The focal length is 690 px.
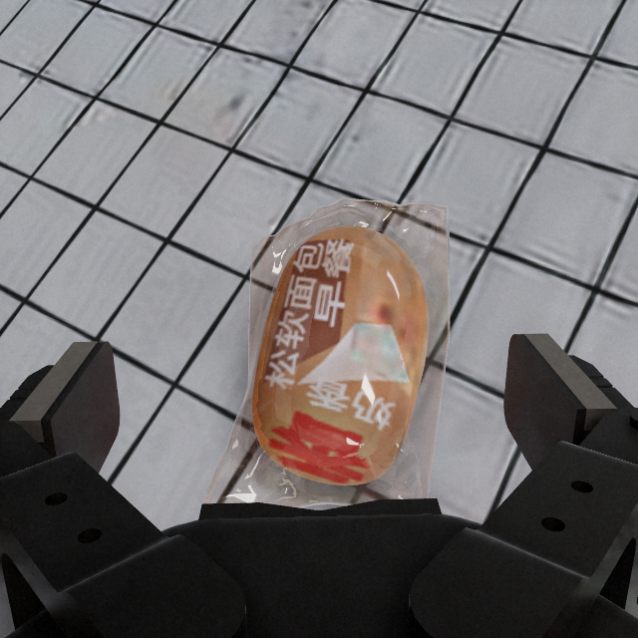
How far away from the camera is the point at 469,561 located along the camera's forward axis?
0.07m

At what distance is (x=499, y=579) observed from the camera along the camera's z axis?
0.06 metres

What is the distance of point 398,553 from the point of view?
0.08 m

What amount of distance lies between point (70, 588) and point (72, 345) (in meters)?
0.08

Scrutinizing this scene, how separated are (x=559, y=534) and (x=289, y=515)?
0.108 ft

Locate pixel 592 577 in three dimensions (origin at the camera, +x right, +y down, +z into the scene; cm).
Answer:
(2.7, 2.5, 6.7)

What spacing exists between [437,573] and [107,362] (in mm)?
97

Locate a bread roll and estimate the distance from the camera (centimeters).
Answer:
[328, 420], 18.9 centimeters

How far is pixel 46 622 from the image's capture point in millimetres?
70

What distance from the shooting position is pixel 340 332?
19.8 centimetres

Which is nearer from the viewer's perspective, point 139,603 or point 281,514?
point 139,603

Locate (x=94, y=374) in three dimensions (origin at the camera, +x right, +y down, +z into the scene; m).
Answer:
(-0.044, 0.011, 0.133)

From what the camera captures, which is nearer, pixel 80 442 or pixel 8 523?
pixel 8 523

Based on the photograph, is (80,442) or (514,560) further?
(80,442)

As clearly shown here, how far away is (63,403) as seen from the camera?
11.6 centimetres

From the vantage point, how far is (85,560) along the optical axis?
0.229ft

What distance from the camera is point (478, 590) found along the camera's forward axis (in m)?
0.06

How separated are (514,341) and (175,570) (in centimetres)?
9.8
